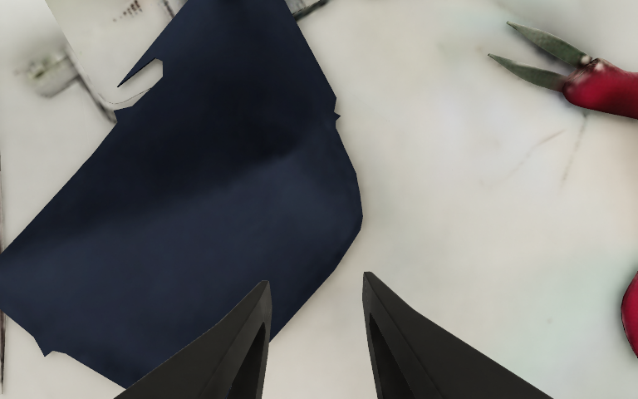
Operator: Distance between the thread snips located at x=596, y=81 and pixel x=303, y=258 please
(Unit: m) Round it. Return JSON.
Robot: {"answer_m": 0.20}
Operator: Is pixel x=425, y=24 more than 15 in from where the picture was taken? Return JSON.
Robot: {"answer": false}
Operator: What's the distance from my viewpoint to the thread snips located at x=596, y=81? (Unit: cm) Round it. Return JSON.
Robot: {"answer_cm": 17}
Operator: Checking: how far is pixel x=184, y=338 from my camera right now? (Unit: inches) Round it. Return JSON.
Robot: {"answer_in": 7}
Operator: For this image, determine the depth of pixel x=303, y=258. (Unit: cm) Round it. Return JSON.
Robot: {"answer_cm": 18}
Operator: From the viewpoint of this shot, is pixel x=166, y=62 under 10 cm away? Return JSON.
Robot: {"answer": false}
